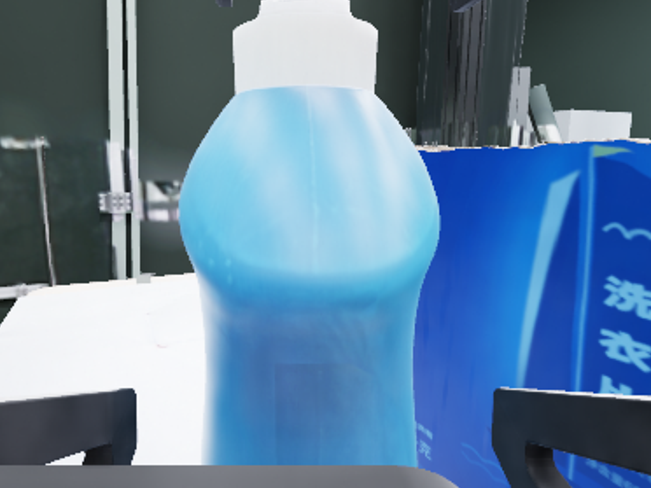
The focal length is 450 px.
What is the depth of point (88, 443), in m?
0.081
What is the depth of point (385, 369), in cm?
7.6
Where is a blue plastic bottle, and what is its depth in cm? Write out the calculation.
Location: (291, 271)
Edge pixels: (196, 274), (425, 275)
Apparent span = √((425 - 196)² + (275 - 274)²) = 229 px
Actual span ≈ 3.4 cm
Distance = focal length × actual span / apparent span = 450 × 3.4 / 229 = 6.7 cm
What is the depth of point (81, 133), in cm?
176.8
